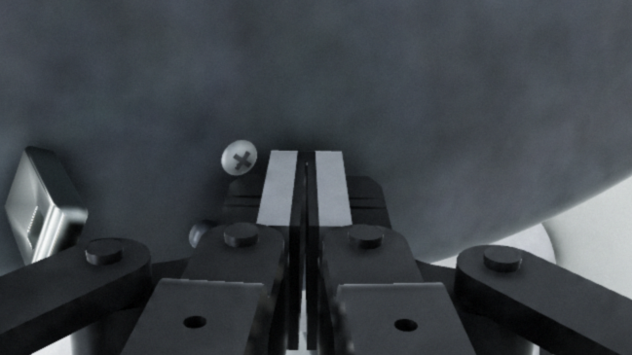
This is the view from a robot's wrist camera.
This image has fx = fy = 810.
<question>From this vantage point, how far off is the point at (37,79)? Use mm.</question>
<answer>131 mm</answer>
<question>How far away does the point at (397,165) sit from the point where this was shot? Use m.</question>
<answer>0.175 m</answer>
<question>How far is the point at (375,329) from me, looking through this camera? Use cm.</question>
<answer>8.4 cm</answer>
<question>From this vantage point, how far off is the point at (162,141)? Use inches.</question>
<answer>5.8 in</answer>
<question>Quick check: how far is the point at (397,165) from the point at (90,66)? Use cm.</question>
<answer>7.1 cm</answer>
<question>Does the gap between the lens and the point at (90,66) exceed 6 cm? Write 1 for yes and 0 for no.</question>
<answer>1</answer>
